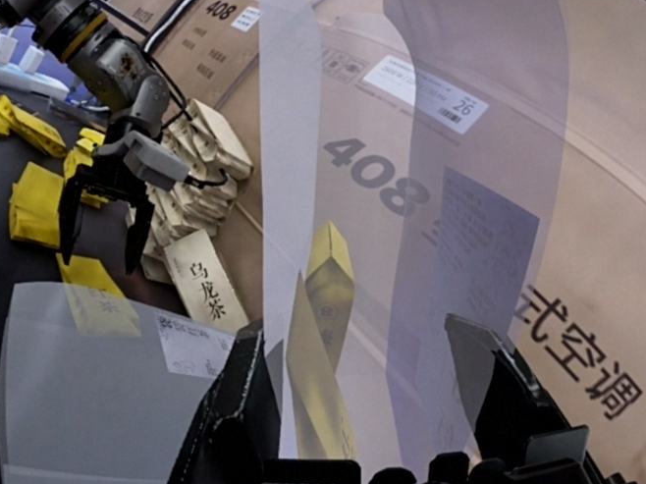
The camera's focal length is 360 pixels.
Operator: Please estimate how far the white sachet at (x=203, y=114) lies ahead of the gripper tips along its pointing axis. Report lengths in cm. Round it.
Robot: 35 cm
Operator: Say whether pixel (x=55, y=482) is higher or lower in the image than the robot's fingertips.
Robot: lower
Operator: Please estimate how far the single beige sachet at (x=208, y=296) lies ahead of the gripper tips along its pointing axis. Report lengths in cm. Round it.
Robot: 24 cm
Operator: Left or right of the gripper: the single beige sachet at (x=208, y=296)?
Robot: left
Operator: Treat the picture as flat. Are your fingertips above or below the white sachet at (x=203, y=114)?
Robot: below
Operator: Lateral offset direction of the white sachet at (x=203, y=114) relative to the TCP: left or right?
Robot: left
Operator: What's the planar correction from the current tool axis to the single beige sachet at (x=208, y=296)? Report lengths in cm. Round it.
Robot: left by 15 cm; down by 12 cm
